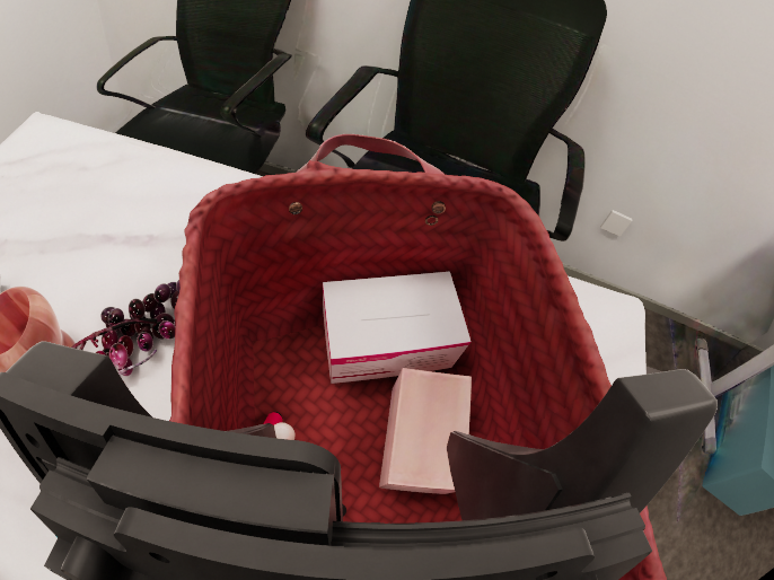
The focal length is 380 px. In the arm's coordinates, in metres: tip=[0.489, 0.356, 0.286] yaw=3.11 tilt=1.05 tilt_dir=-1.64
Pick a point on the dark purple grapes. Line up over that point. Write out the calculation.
Dark purple grapes: at (122, 356)
Where the gripper would land: (347, 473)
Error right in the image ≈ -0.229 m
Error up in the image ≈ 0.075 m
Image right, in the arm's axes = (cos(yaw), sin(yaw)) = (cos(3.11), sin(3.11)) = (-1.000, 0.032)
Image up, in the arm's axes = (-sin(yaw), cos(yaw)) = (-0.032, -1.000)
Move = error right × image right + error up × image up = -0.229 × (-1.000, 0.032) + 0.075 × (-0.032, -1.000) = (0.227, -0.082) m
Goal = tip + move = (0.489, 0.356) + (0.227, -0.082) = (0.716, 0.274) m
Distance to move = √(0.227² + (-0.082)²) = 0.241 m
Lined up to begin with (within 0.02 m)? 0.241 ≥ 0.02, so no
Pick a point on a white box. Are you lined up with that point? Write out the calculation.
White box: at (381, 333)
Where the gripper would land: (347, 473)
Error right in the image ≈ 0.021 m
Error up in the image ≈ 0.113 m
Image right, in the arm's axes = (cos(yaw), sin(yaw)) = (cos(3.11), sin(3.11)) = (-1.000, 0.032)
Image up, in the arm's axes = (-sin(yaw), cos(yaw)) = (-0.032, -1.000)
Move = error right × image right + error up × image up = 0.021 × (-1.000, 0.032) + 0.113 × (-0.032, -1.000) = (-0.025, -0.112) m
Goal = tip + move = (0.489, 0.356) + (-0.025, -0.112) = (0.464, 0.244) m
Distance to move = √((-0.025)² + (-0.112)²) = 0.115 m
Lined up (within 0.02 m)? 0.115 ≥ 0.02, so no
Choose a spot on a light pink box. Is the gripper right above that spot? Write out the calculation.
Light pink box: at (404, 462)
Where the gripper would land: (347, 473)
Error right in the image ≈ 0.042 m
Error up in the image ≈ 0.005 m
Image right, in the arm's axes = (cos(yaw), sin(yaw)) = (cos(3.11), sin(3.11)) = (-1.000, 0.032)
Image up, in the arm's axes = (-sin(yaw), cos(yaw)) = (-0.032, -1.000)
Move = error right × image right + error up × image up = 0.042 × (-1.000, 0.032) + 0.005 × (-0.032, -1.000) = (-0.042, -0.004) m
Goal = tip + move = (0.489, 0.356) + (-0.042, -0.004) = (0.447, 0.352) m
Distance to move = √((-0.042)² + (-0.004)²) = 0.042 m
Lined up (within 0.02 m)? 0.042 ≥ 0.02, so no
